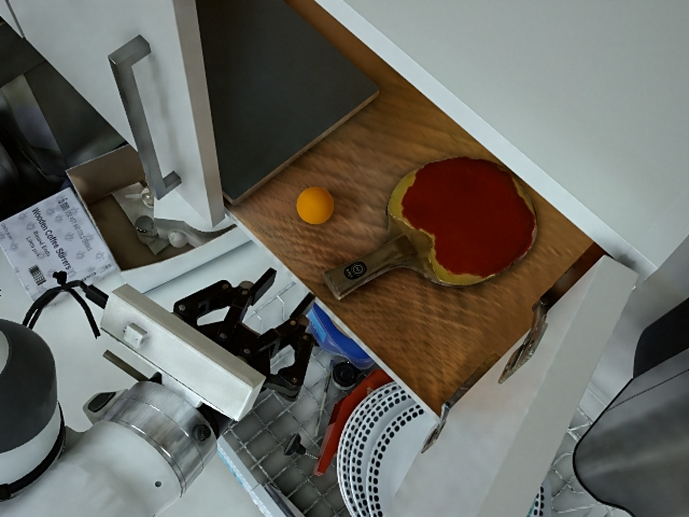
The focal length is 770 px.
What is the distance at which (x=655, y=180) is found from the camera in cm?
38.7

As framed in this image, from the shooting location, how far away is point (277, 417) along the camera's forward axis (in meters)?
1.243

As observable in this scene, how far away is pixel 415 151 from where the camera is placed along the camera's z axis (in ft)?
2.931

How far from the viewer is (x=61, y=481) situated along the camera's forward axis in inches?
21.30

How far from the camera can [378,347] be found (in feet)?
2.617

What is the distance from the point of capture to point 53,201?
1.292 metres

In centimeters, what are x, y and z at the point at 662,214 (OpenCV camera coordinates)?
(15.6, -2.1, 37.9)

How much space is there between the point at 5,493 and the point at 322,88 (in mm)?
551

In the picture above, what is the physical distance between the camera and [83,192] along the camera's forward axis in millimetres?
1327

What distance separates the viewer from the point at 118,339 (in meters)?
0.593

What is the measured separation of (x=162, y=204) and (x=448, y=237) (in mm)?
596

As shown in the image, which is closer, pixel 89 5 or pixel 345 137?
pixel 89 5

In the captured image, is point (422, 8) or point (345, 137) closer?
point (422, 8)

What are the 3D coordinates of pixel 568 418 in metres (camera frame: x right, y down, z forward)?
(0.098, 0.070, 0.339)

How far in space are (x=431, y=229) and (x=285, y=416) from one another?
53.5cm

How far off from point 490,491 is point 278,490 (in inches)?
36.66

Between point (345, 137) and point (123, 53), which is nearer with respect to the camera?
point (123, 53)
